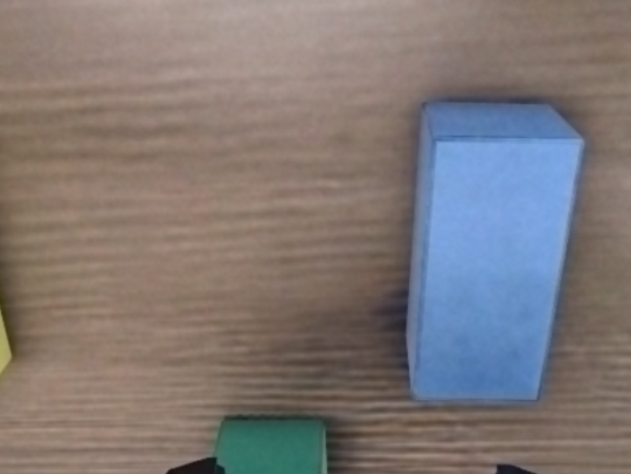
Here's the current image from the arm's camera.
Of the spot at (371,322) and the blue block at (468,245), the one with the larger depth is the spot at (371,322).
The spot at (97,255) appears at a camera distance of one hundred eighty-five millimetres.
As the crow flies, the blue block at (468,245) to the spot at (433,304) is fifteen millimetres.
